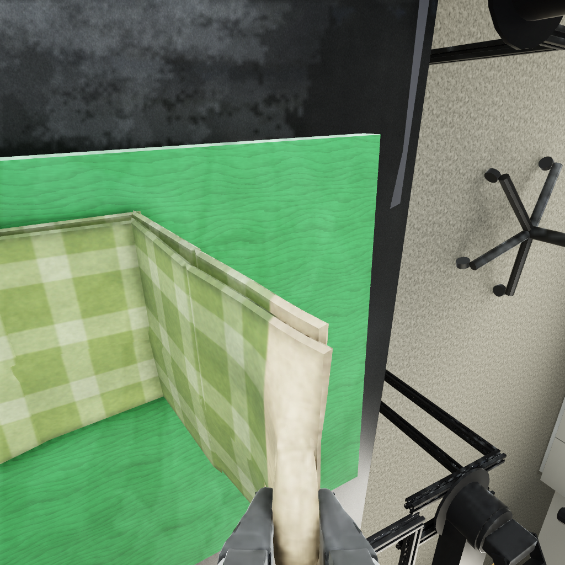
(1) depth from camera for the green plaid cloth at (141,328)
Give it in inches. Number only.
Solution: 10.2
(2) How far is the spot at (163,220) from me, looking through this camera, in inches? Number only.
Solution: 10.2
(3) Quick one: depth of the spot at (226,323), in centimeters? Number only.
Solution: 15.4
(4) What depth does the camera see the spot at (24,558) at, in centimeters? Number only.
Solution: 28.8
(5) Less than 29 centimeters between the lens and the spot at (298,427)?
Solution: yep
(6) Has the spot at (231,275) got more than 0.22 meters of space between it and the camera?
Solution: nope
